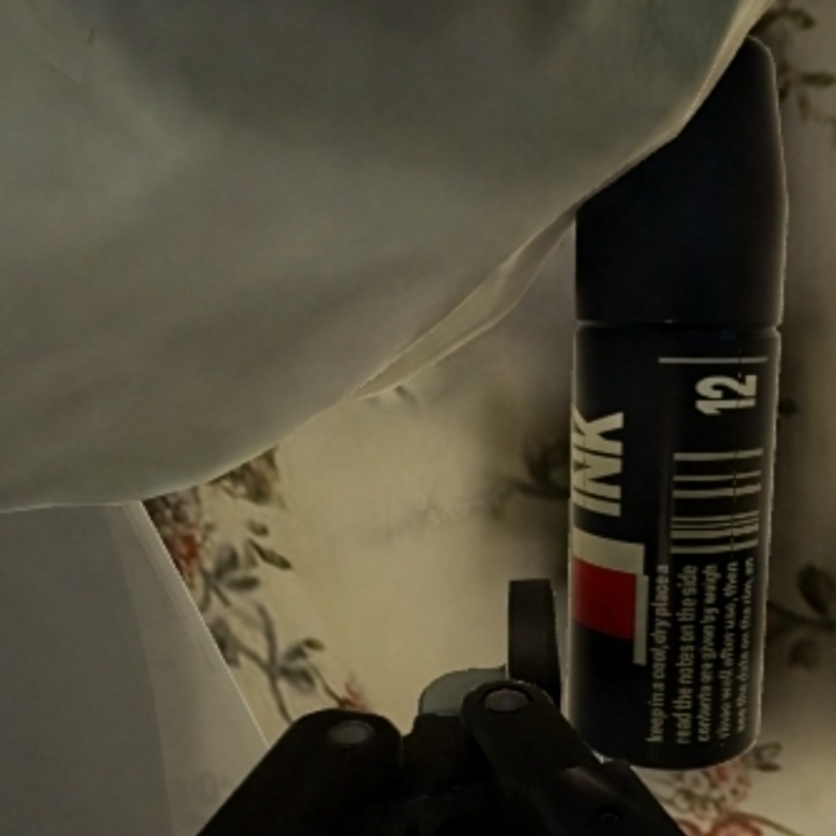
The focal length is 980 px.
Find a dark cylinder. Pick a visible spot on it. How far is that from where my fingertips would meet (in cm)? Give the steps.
Where the fingertips would meet: pixel (689, 621), depth ≈ 17.0 cm
Dark cylinder: pixel (692, 499), depth ≈ 15.4 cm
Ahead = object depth − fingertip depth = 15.4 − 17.0 = -1.6 cm
Right of the fingertips ≈ -0.2 cm
Down from the fingertips ≈ -2.2 cm
Straight-line distance = √(ahead² + right² + down²) = √((-1.6)² + (-0.2)² + (-2.2)²) = 2.7 cm
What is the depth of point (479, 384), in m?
0.19
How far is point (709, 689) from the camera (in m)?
0.16
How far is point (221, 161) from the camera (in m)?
0.06
